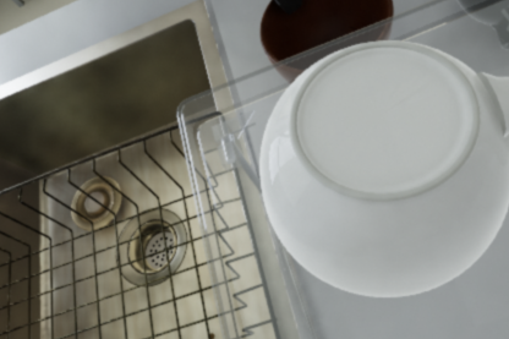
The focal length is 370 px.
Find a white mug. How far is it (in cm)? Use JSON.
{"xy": [361, 167], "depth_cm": 11.5}
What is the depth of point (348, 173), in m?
0.115
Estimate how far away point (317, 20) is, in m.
0.349
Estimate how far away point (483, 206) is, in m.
0.114
